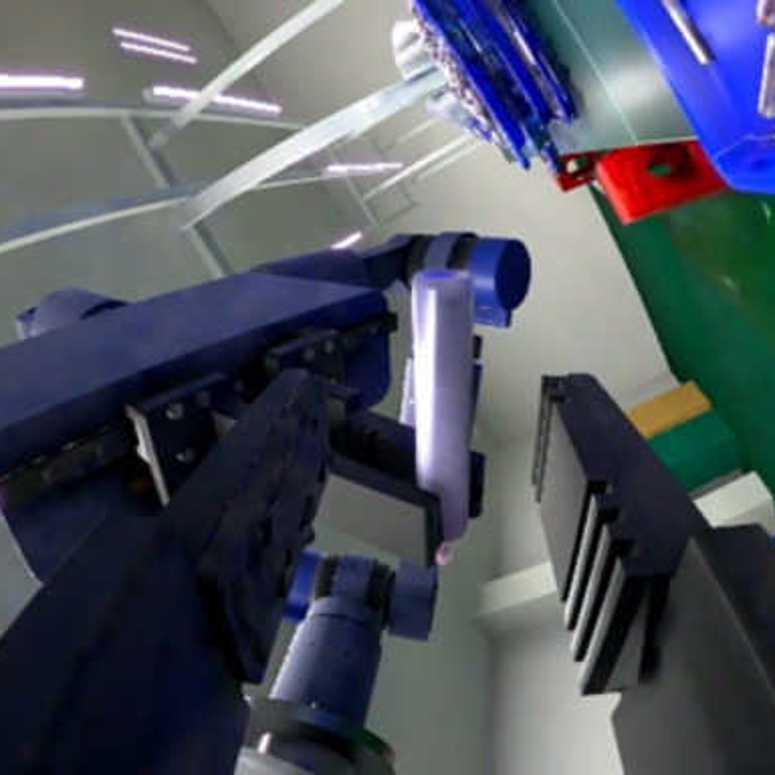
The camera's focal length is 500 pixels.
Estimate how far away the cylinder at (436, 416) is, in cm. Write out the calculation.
Real size: about 1.0 cm
Edges: (415, 416), (470, 416)
Size in pixels = 470 - 415 = 55 px
Distance from the camera = focal length * real size / size in pixels = 500 * 1.0 / 55 = 9.1 cm
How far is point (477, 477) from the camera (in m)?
0.106
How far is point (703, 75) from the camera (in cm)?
24.1
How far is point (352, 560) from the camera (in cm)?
53.7
